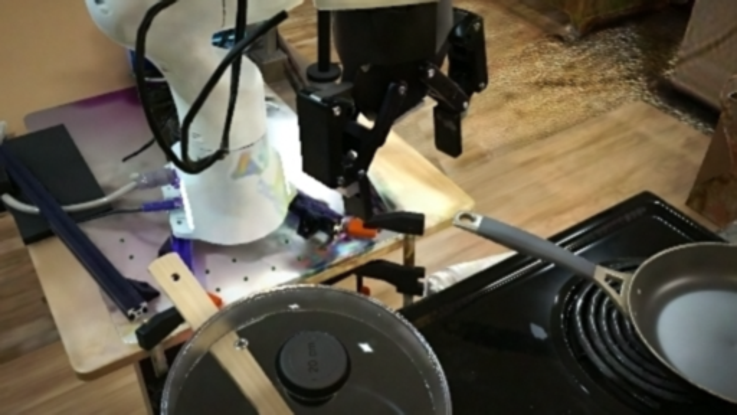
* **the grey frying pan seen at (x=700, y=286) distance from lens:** 737 mm
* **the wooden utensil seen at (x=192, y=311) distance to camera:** 569 mm
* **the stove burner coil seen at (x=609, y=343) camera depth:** 686 mm
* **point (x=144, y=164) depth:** 1147 mm
